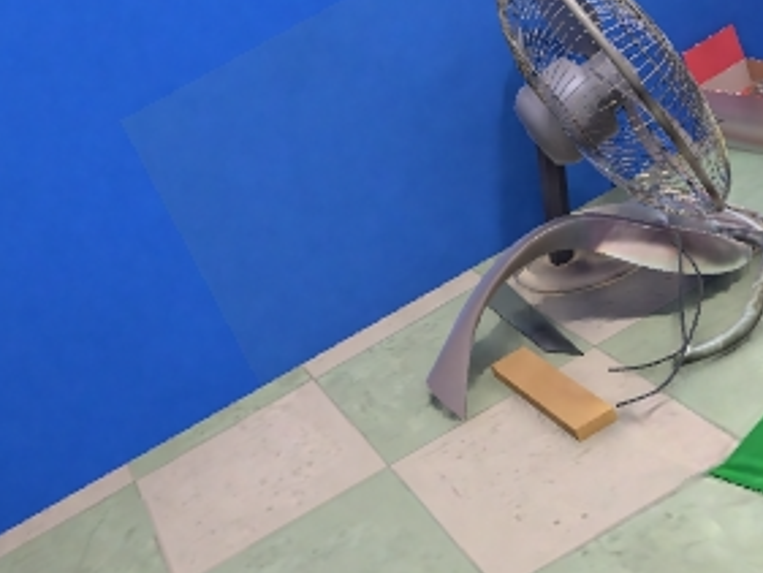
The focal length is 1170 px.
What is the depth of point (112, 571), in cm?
149.8
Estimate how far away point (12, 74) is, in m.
1.506
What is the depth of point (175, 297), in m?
1.661
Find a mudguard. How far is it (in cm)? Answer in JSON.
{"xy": [446, 384], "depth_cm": 145.1}
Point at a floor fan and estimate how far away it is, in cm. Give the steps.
Position in the image: (563, 109)
Opposite edges: (516, 104), (678, 57)
Size in pixels = sqrt((678 - 516)^2 + (104 - 57)^2) = 169 px
True size ≈ 20.8 cm
Distance from the camera = focal length * true size / size in pixels = 1170 * 20.8 / 169 = 144.0 cm
